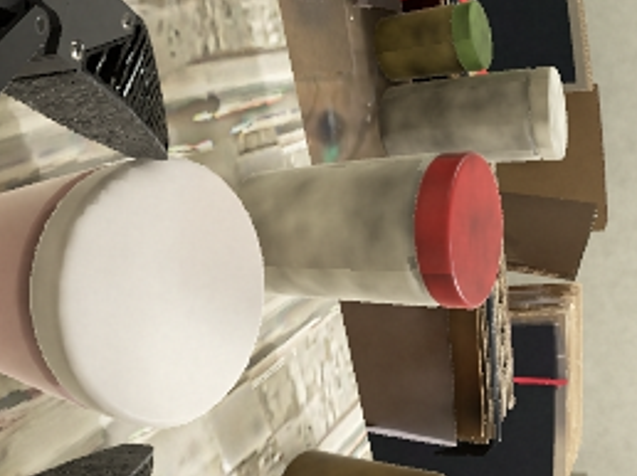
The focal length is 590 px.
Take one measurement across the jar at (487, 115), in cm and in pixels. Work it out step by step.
Real span ≈ 21.0 cm
Opposite edges: (377, 120), (564, 112)
Apparent span = sqrt((564 - 377)^2 + (120 - 112)^2) = 187 px
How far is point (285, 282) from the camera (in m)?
0.39
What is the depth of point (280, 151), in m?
0.44
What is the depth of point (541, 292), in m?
1.77
